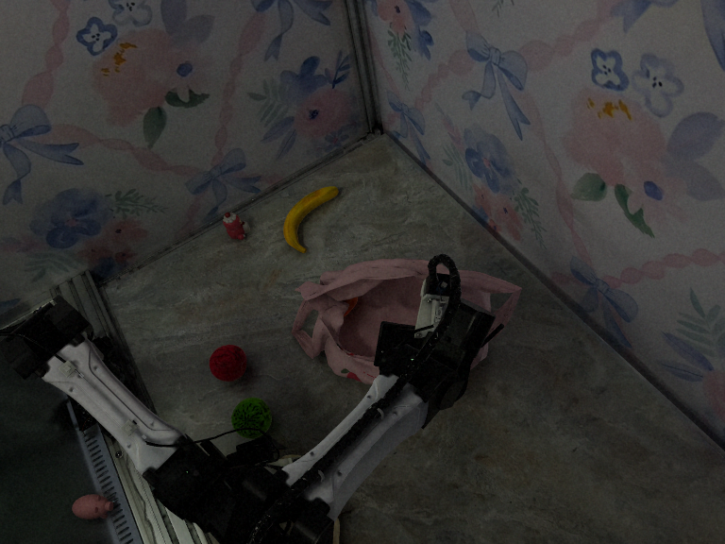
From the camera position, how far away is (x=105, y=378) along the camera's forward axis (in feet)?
2.348

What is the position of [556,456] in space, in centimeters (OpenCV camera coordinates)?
(29.9, 28.4, 94.6)

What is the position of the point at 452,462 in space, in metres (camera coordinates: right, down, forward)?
(0.142, 0.299, 0.965)

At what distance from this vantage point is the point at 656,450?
929mm

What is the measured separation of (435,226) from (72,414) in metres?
0.775

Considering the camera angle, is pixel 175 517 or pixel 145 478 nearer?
pixel 145 478

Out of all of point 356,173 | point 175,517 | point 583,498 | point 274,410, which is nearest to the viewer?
point 583,498

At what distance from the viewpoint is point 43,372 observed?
27.23 inches

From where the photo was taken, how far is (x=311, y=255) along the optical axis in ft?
4.107

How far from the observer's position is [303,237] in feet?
4.210

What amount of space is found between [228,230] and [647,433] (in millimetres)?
864

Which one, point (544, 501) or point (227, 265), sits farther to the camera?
point (227, 265)

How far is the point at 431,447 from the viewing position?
0.984 meters

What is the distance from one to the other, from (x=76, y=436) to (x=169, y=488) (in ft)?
1.534

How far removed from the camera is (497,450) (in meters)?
0.965

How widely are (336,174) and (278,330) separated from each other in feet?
1.335

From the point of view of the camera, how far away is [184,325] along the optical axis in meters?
1.198

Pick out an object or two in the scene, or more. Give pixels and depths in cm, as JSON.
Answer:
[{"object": "red wrinkled ball", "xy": [226, 364], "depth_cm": 106.6}, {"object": "pink toy", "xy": [96, 504], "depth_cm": 97.2}, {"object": "yellow banana", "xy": [309, 199], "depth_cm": 130.1}]
